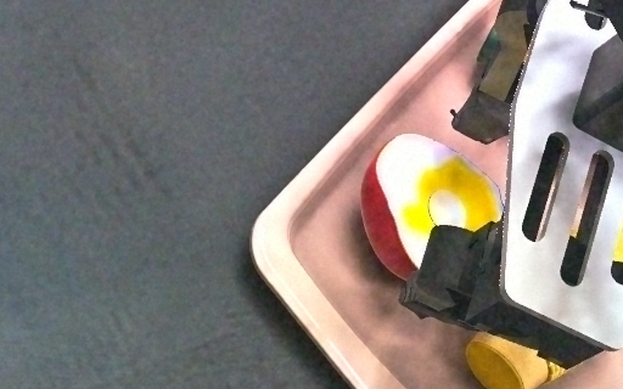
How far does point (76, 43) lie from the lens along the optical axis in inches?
29.23

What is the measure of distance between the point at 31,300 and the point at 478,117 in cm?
16.4

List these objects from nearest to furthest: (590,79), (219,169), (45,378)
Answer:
(590,79) < (45,378) < (219,169)

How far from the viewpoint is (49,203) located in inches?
28.30

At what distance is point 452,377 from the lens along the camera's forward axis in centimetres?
75.0

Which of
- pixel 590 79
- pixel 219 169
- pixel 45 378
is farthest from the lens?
pixel 219 169

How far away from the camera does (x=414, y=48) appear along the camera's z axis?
79.3cm

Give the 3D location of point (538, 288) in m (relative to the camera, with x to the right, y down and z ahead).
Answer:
(0.064, 0.026, 0.616)

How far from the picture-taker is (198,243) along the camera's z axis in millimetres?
734

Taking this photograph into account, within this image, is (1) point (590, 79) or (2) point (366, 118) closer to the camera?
(1) point (590, 79)

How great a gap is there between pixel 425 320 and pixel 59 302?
5.06 inches

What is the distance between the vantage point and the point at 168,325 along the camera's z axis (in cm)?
72.0

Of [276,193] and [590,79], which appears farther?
[276,193]

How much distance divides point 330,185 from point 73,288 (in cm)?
9.9

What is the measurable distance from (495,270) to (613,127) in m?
0.054

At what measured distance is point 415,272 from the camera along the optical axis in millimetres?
709

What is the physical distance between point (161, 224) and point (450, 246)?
118mm

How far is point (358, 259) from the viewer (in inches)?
29.61

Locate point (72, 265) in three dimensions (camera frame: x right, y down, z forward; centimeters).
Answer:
(-7.7, 2.3, 71.4)

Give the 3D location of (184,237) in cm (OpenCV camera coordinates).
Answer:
(-4.2, 1.4, 73.3)

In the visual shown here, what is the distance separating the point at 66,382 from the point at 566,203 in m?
0.176

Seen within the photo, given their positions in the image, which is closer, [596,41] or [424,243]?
[596,41]

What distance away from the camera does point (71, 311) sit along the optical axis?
70.9cm
